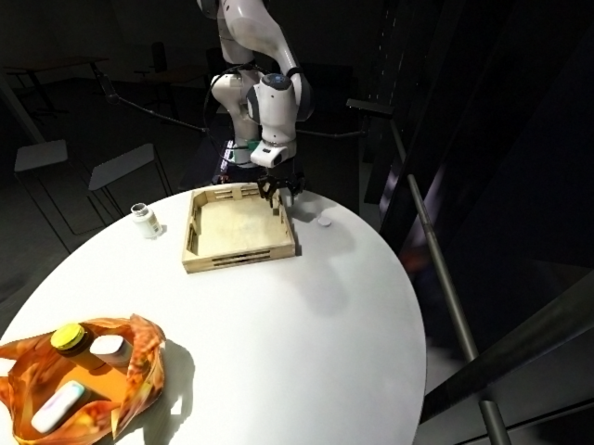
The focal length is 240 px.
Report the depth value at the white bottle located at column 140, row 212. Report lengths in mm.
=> Approximately 653 millimetres
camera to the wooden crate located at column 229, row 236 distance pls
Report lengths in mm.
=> Approximately 715 millimetres
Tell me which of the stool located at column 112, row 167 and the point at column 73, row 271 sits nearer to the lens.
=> The point at column 73, row 271
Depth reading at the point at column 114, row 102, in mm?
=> Approximately 807 millimetres
